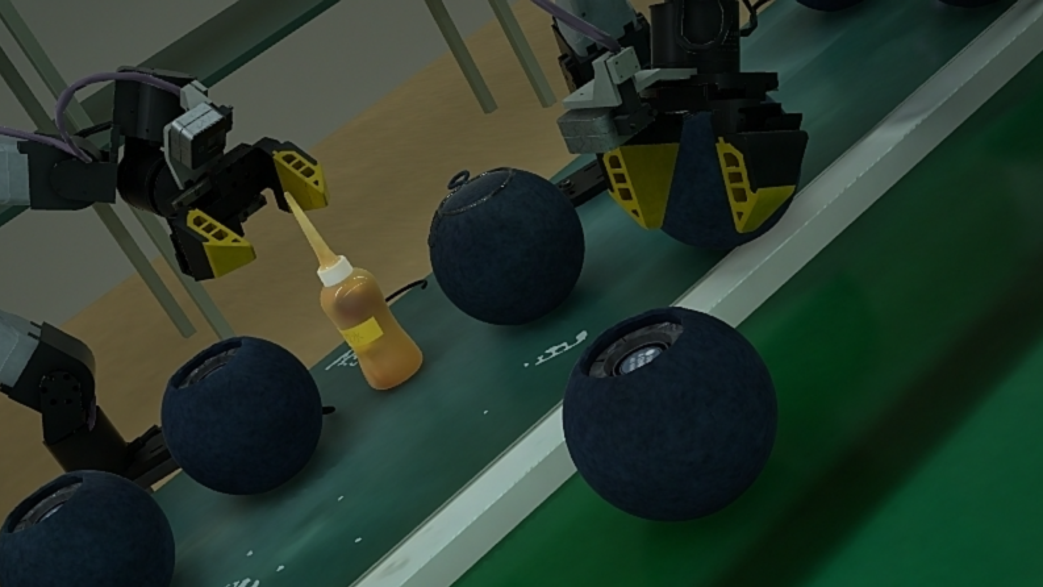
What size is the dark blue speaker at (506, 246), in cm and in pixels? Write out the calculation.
Real span ≈ 12.9 cm
Opposite edges: (430, 227), (582, 265)
Span in pixels = sqrt((582 - 430)^2 + (265 - 227)^2) = 157 px
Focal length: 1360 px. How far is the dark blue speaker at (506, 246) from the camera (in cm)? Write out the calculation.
Depth = focal length * real span / span in pixels = 1360 * 12.9 / 157 = 111.7 cm
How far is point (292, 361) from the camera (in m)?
1.10
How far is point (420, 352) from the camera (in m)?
1.18
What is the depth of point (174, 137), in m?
1.12
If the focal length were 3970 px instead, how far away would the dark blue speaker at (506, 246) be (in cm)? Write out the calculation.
Depth = focal length * real span / span in pixels = 3970 * 12.9 / 157 = 326.2 cm
